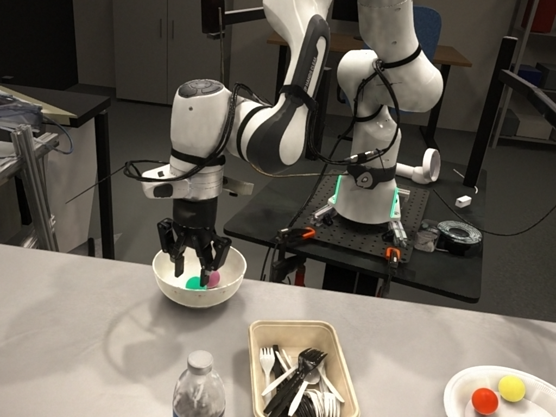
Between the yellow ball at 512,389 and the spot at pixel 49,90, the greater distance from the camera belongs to the spot at pixel 49,90.
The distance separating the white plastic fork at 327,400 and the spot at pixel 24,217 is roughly 2267 mm.
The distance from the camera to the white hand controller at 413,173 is 1672 mm.
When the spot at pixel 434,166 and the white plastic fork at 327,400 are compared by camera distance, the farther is the spot at pixel 434,166.
